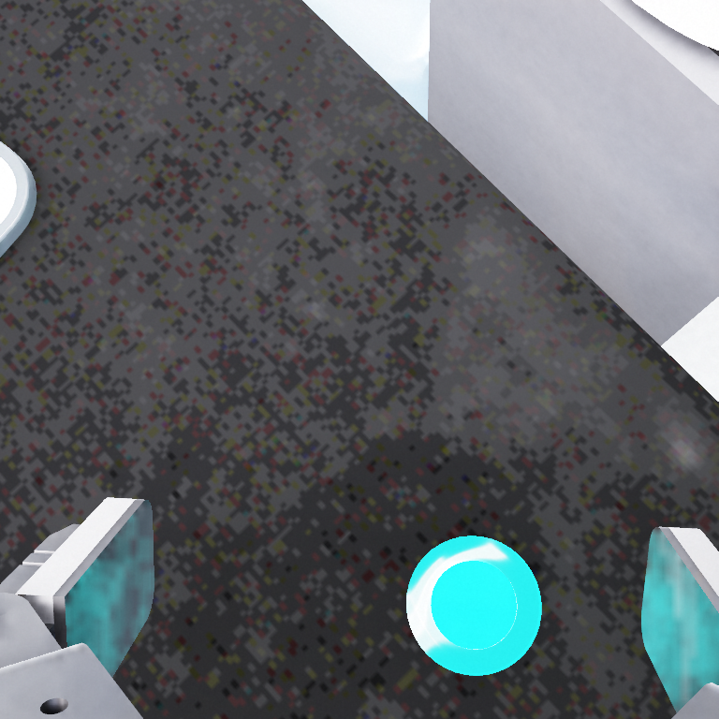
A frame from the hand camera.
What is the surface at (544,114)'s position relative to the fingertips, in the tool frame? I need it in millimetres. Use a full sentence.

In the tool frame, the surface at (544,114) is offset from the fingertips by 46 mm to the right, 85 mm up and 157 mm forward.

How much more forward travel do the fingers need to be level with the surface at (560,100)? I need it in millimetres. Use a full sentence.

The forward distance from the fingertips along the approach axis to the surface at (560,100) is 142 mm.

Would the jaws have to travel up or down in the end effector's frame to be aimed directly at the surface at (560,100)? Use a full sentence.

To aim directly at the surface at (560,100), the end effector must shift, in its own frame, up.

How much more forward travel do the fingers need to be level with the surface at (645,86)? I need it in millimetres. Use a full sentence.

To be level with the surface at (645,86), the gripper must still advance 101 mm.

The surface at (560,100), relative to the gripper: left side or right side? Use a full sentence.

The surface at (560,100) is positioned to the gripper's right.

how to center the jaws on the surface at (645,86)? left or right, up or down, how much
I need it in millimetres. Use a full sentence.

Pointing the fingers straight at the surface at (645,86) calls for a shift of 64 mm to the right and 89 mm up.

